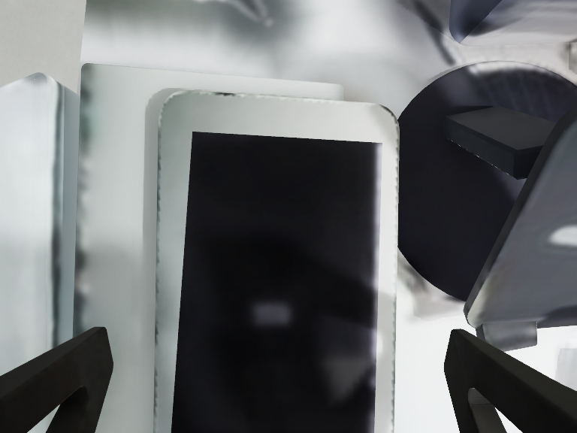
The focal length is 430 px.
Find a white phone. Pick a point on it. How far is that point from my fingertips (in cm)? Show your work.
Where the fingertips would meet: at (279, 346), depth ≈ 11.4 cm
White phone: at (236, 293), depth ≈ 12.2 cm
Forward = object depth - fingertip depth = 12.2 - 11.4 = 0.8 cm
Right of the fingertips ≈ -1.2 cm
Down from the fingertips ≈ -1.3 cm
Total distance = sqrt(forward^2 + right^2 + down^2) = sqrt(0.8^2 + (-1.2)^2 + (-1.3)^2) = 1.9 cm
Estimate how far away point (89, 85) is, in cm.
13.1
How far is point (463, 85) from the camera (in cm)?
16.1
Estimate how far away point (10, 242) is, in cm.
13.1
